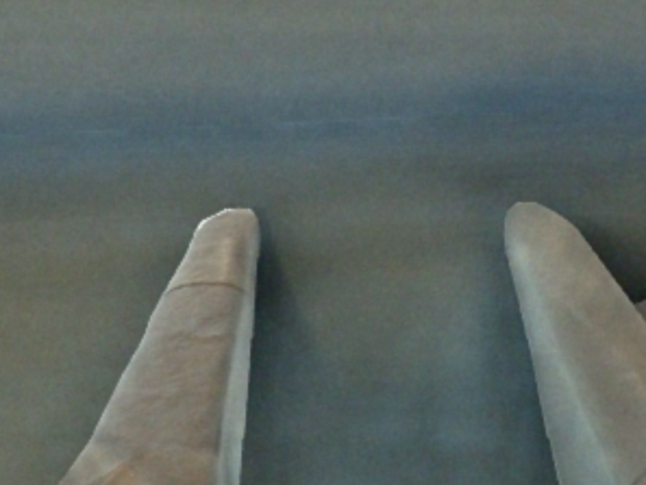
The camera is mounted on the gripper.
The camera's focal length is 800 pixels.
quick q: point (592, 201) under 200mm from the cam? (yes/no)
Yes.
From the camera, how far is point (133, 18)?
About 190mm.
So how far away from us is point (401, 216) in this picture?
About 129mm.
